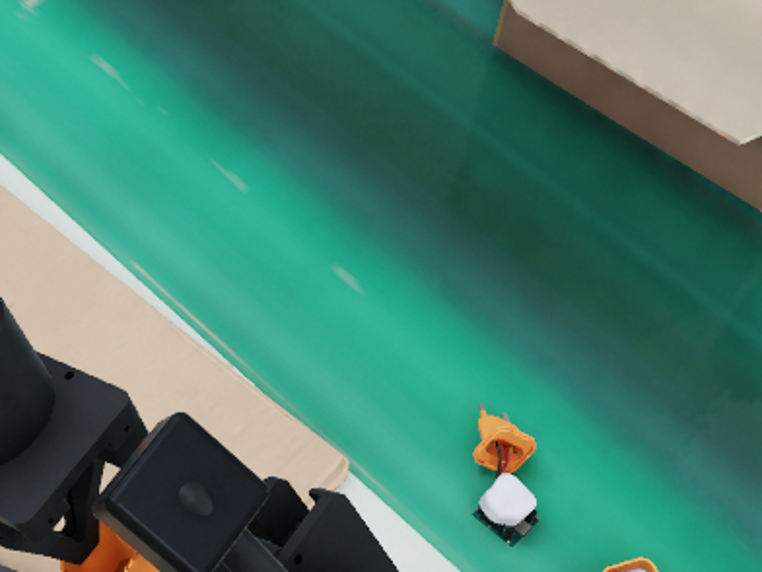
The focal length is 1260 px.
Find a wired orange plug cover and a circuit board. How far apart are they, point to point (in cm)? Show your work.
Wired orange plug cover: pixel (494, 427), depth ≈ 73.7 cm
Circuit board: pixel (518, 504), depth ≈ 71.1 cm
Gap across the image ≈ 4.5 cm
Depth gap = 73.7 − 71.1 = 2.6 cm
Straight-line distance = √(gap across the image² + depth gap²) = √(4.5² + 2.6²) = 5.2 cm
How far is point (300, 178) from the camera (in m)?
0.86
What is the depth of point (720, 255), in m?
0.85
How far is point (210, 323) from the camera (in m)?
0.80
